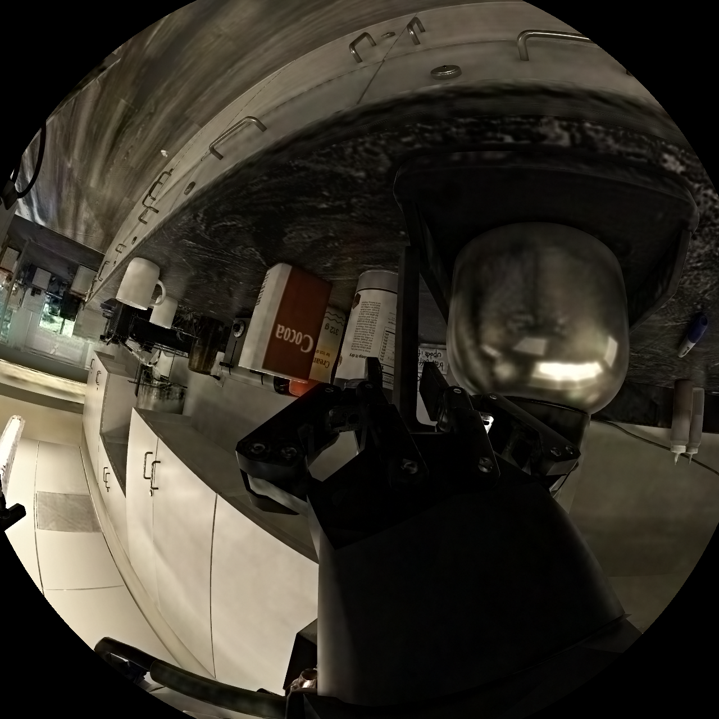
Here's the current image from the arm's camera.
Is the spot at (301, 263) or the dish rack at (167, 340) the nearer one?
The spot at (301, 263)

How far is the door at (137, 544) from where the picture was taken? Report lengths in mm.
~732 mm

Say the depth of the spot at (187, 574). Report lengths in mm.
~524 mm

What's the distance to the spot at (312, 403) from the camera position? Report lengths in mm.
~110 mm

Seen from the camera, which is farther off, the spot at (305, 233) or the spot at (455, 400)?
The spot at (305, 233)

